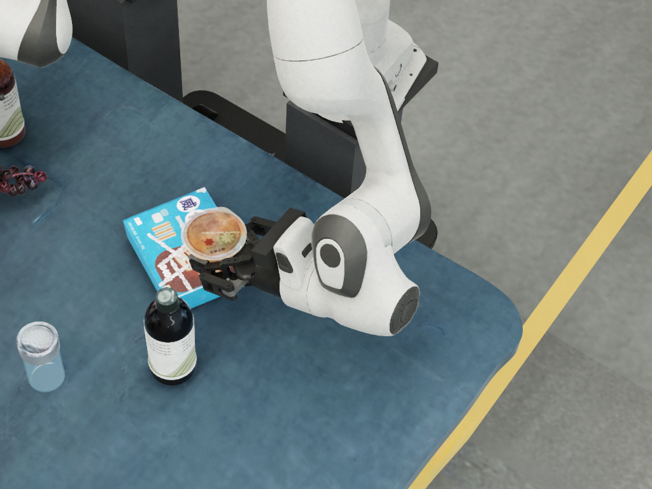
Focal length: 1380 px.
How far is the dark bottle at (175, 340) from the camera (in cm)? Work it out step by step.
Actual span ~ 6.6 cm
Edges: (146, 344), (194, 339)
Apparent span = sqrt((194 - 146)**2 + (344 - 339)**2) = 48 px
Distance = focal length * actual span / apparent span = 1380 * 6.6 / 48 = 189.8 cm
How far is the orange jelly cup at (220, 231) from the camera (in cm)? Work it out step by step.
Actual span ~ 9.1 cm
Edges: (183, 245), (243, 223)
Apparent span = sqrt((243 - 183)**2 + (245 - 223)**2) = 64 px
Distance = focal length * actual span / apparent span = 1380 * 9.1 / 64 = 196.2 cm
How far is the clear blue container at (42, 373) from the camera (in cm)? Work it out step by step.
Actual span ~ 5.2 cm
Edges: (27, 378), (63, 368)
Apparent span = sqrt((63 - 27)**2 + (378 - 368)**2) = 37 px
Distance = focal length * actual span / apparent span = 1380 * 5.2 / 37 = 193.9 cm
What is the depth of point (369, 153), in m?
1.786
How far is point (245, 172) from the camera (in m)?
2.179
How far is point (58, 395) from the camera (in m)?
1.936
